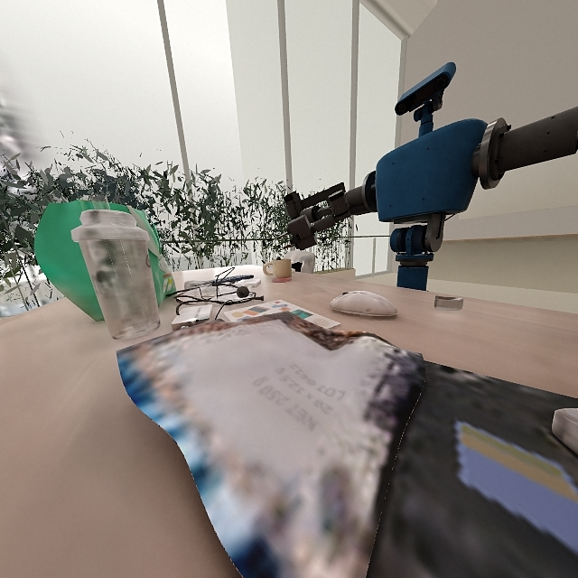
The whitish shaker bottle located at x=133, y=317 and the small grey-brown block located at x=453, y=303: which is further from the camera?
small grey-brown block
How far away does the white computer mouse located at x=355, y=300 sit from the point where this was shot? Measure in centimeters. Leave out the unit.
35.9
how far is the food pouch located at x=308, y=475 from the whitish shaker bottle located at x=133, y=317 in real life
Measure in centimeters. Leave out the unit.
34.9
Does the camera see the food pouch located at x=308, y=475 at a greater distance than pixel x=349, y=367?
no
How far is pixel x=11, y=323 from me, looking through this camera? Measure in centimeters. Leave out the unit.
42.5
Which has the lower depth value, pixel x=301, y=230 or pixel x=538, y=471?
pixel x=538, y=471
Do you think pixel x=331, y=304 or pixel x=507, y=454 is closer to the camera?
pixel x=507, y=454
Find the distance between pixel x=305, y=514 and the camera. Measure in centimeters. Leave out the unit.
8.3
